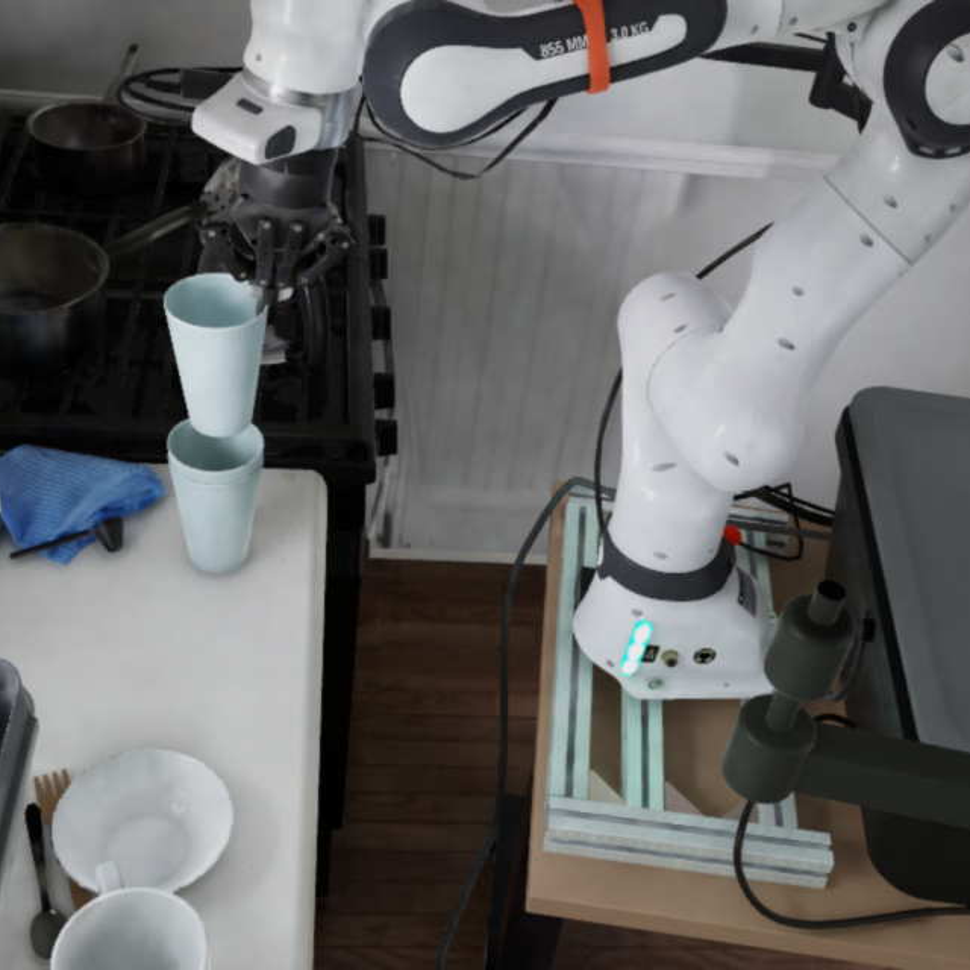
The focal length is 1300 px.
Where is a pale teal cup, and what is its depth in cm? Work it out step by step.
Location: (209, 358)
Edge pixels: (208, 273), (243, 430)
Span in the image = sqrt((243 - 208)**2 + (430 - 273)**2) = 161 px
Real span ~ 14.4 cm
Depth = focal length * real span / span in the image = 1300 * 14.4 / 161 = 116.3 cm
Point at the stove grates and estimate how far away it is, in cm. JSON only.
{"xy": [358, 226], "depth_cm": 177.3}
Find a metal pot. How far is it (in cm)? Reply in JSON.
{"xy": [32, 328], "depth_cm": 137.7}
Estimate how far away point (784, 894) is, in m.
1.23
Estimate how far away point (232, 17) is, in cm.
195.7
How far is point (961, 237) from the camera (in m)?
2.28
